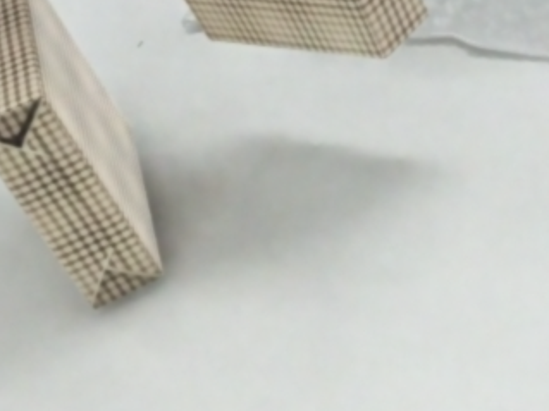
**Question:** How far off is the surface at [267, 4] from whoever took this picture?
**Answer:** ~1068 millimeters

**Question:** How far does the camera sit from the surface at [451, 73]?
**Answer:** ~1125 millimeters

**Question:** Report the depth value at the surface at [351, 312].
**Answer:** ~1048 millimeters

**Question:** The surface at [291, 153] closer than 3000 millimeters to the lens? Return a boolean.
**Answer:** true

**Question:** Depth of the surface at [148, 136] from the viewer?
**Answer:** ~1181 millimeters

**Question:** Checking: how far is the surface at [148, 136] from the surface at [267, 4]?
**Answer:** ~131 millimeters

